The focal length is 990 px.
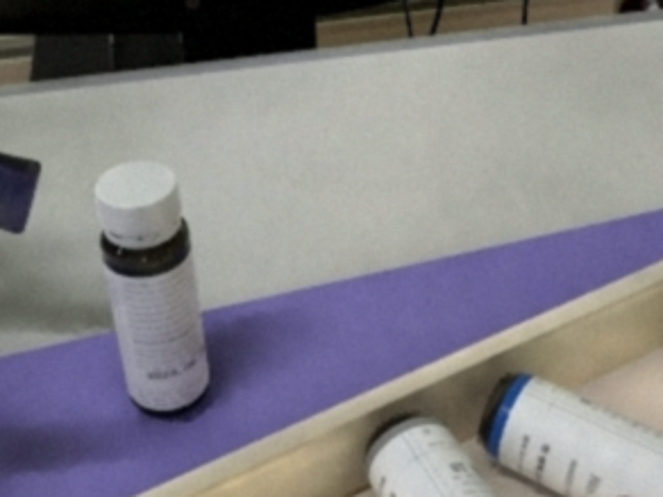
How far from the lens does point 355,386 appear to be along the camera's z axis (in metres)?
0.300

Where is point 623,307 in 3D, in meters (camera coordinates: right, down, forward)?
(0.080, 0.016, 0.290)

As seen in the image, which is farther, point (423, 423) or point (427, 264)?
point (427, 264)

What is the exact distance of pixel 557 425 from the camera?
256mm

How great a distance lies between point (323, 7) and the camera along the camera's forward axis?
23.71 inches

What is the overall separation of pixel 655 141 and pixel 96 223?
21.8 cm

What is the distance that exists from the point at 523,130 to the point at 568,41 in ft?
0.267

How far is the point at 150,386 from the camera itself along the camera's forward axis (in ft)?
0.912

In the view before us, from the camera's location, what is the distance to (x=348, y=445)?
258mm

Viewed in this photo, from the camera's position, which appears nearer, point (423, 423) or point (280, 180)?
point (423, 423)

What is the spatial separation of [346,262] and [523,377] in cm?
9.5

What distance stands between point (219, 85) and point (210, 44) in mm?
172

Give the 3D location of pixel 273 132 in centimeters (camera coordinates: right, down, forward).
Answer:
(-2.4, -4.8, 41.1)

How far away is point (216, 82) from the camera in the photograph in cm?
44.6

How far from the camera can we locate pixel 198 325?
0.905 feet

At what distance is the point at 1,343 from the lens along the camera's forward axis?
31.7 cm

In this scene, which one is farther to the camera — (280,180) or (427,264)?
(280,180)
